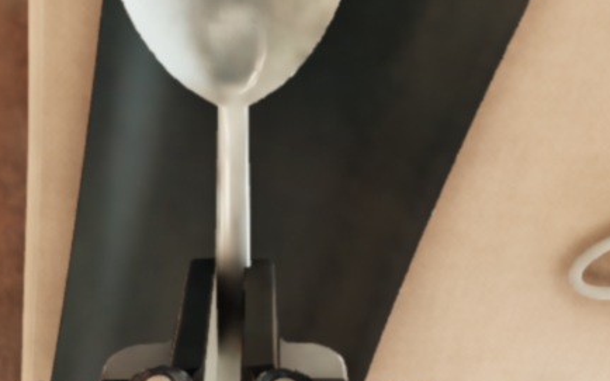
Looking at this photo, what's the depth of the spot at pixel (51, 121) in inches? Answer in JSON.
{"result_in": 7.8}
Tell me how far into the scene the spot at pixel (122, 294) sits, measured from the camera. I need it in inches. Answer in JSON.
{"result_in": 8.3}
Is the spot at pixel (252, 38) further away from the camera than the spot at pixel (193, 255)? Answer in JSON.
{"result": false}
What distance separates the spot at pixel (191, 0) from the camera in inches? Answer in JSON.
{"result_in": 5.0}
depth check: the spot at pixel (159, 377) vs the spot at pixel (602, 350), which is farther
Answer in JSON.
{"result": "spot at pixel (602, 350)"}
Not the pixel distance, the real one: how far is the spot at pixel (193, 255) from the spot at pixel (51, 121) in inches? Answer in JSON.
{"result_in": 2.4}
